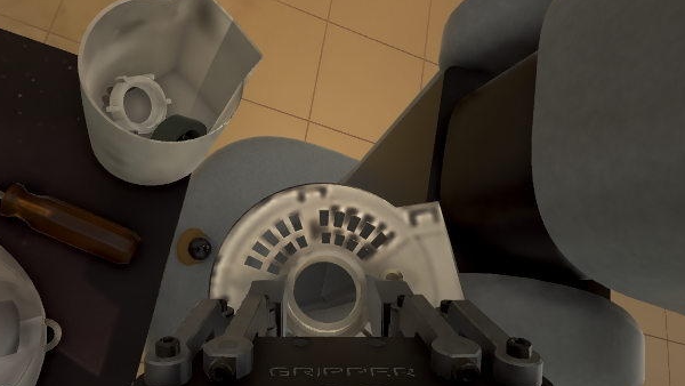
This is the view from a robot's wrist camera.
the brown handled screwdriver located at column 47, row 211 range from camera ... 0.36 m
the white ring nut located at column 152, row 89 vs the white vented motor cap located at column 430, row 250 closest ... the white vented motor cap
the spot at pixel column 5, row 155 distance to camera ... 0.37 m
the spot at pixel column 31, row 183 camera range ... 0.38 m
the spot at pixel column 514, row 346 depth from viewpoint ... 0.12 m
